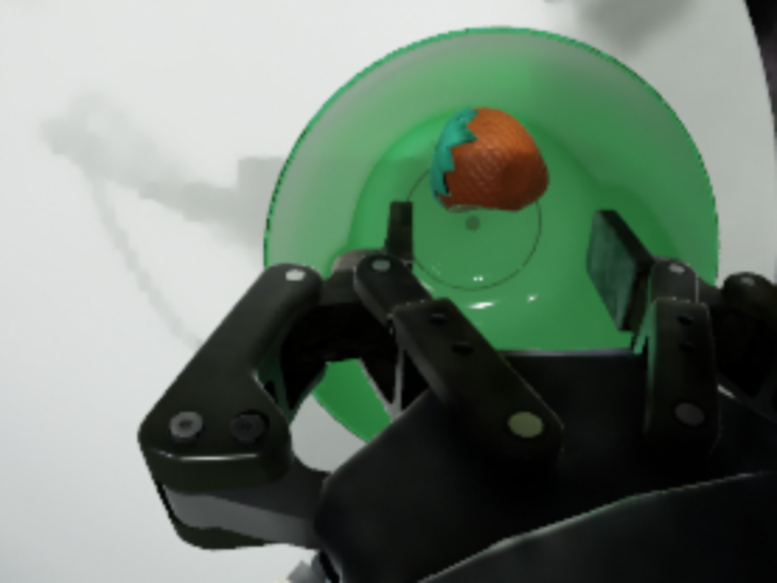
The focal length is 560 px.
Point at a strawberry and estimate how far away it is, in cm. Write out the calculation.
Pixel: (486, 172)
Endpoints: (431, 159), (543, 159)
Size in the image = 543 − 431 = 112 px
True size ≈ 4.4 cm
Depth = focal length × true size ÷ size in the image = 560 × 4.4 ÷ 112 = 22.0 cm
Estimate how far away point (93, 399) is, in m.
0.27
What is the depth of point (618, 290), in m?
0.14
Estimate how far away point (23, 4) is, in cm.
22.6
